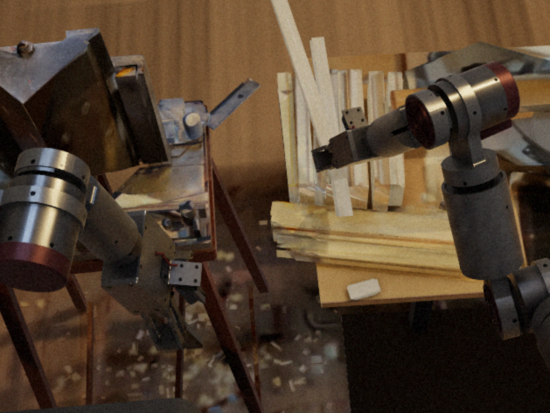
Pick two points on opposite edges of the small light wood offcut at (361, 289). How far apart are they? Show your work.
Physical span: about 4.8 cm
Endpoints: (348, 293), (379, 285)
Span in the image = sqrt((379 - 348)^2 + (293 - 285)^2) = 32 px
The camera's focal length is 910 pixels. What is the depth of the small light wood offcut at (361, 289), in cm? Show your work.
Distance from the camera = focal length * physical span / span in the image = 910 * 4.8 / 32 = 136.5 cm
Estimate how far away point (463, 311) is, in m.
2.192
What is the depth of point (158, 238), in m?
0.949
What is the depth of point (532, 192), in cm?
144.4
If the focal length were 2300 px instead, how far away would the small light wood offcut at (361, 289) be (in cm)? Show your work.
Distance from the camera = focal length * physical span / span in the image = 2300 * 4.8 / 32 = 345.0 cm
